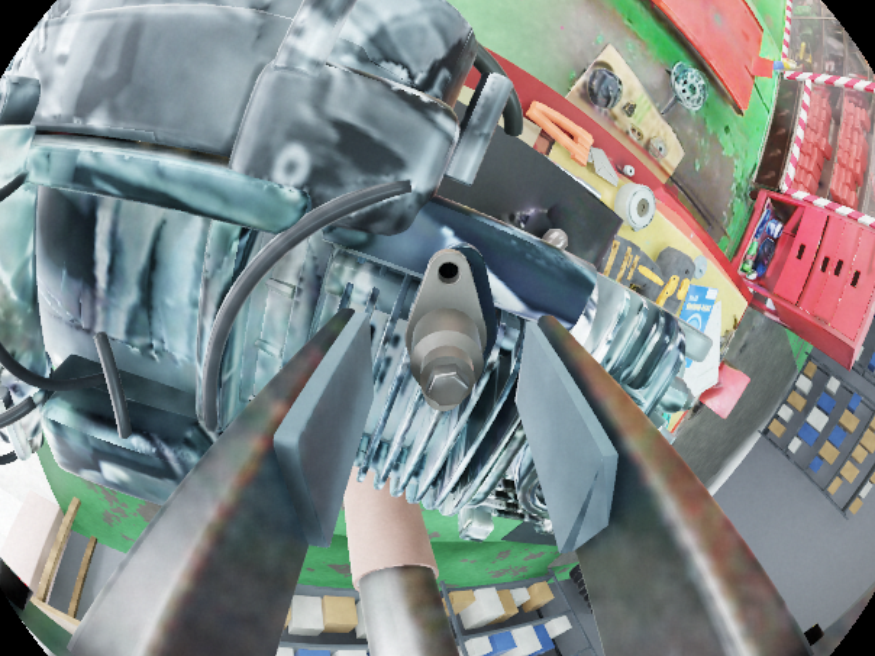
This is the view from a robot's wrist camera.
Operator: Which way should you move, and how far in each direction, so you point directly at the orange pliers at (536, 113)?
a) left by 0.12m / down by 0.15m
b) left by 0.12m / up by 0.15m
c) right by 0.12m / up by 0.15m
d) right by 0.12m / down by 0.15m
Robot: c)
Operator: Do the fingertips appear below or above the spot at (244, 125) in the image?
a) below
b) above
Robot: a)
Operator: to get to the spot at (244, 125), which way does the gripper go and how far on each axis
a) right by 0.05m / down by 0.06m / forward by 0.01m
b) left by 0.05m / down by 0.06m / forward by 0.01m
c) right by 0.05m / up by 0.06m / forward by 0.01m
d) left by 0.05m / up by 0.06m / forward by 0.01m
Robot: d)
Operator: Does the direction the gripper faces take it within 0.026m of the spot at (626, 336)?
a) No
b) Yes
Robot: a)
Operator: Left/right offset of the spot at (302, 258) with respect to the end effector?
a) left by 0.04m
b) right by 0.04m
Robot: a)
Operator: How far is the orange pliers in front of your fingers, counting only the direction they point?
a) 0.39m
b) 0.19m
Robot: a)
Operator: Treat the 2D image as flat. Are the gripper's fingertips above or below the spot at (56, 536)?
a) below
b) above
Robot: b)
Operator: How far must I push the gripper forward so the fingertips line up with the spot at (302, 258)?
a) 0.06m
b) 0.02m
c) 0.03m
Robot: c)
